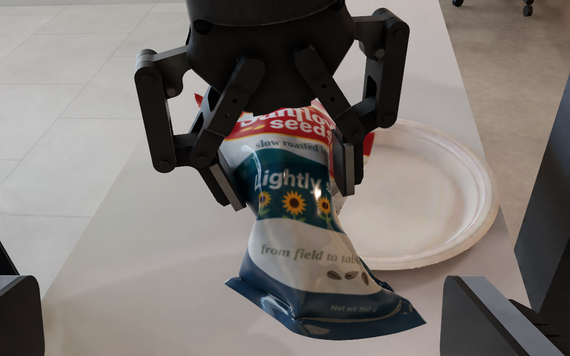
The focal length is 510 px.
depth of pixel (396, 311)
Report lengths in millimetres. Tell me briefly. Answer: The range from the camera to pixel (396, 311) is 310 millimeters.
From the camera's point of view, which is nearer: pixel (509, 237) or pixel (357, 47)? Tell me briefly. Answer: Depth-wise, of pixel (509, 237) and pixel (357, 47), the nearer is pixel (509, 237).
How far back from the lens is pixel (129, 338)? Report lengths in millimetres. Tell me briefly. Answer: The estimated depth of pixel (129, 338) from the camera is 383 millimeters.
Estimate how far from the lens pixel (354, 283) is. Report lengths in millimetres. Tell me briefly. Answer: The z-distance from the camera to pixel (354, 283) is 281 millimeters.
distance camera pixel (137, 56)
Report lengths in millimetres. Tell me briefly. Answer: Pixel (137, 56) has a depth from the camera of 251 millimeters.
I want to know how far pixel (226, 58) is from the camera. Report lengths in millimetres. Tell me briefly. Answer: In this image, the depth of pixel (226, 58) is roughly 243 millimeters.
